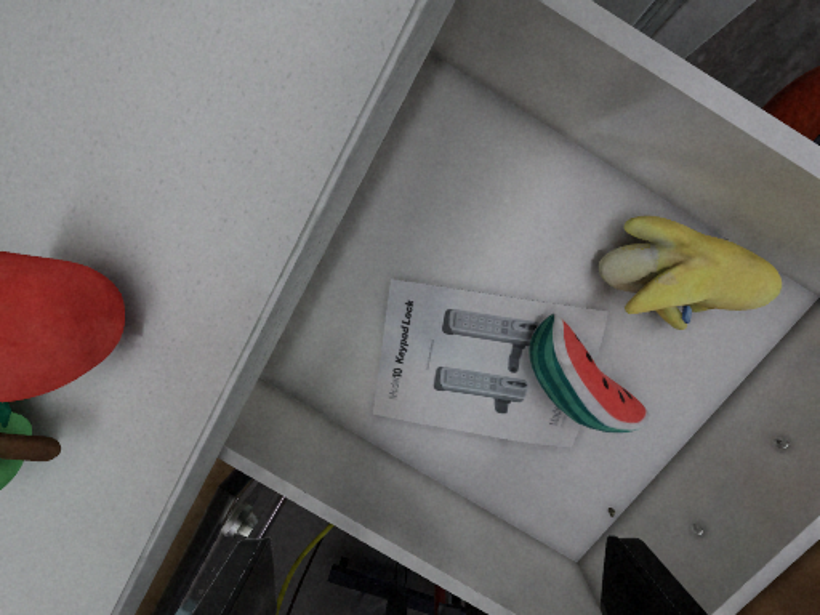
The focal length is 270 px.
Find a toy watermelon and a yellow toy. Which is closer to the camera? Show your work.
Toy watermelon: at (570, 389), depth ≈ 23.2 cm
Yellow toy: at (703, 266), depth ≈ 20.2 cm
Compare the depths: 20.2 < 23.2
Answer: yellow toy
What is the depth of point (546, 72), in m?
0.196
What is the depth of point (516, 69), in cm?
20.8
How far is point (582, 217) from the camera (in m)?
0.257
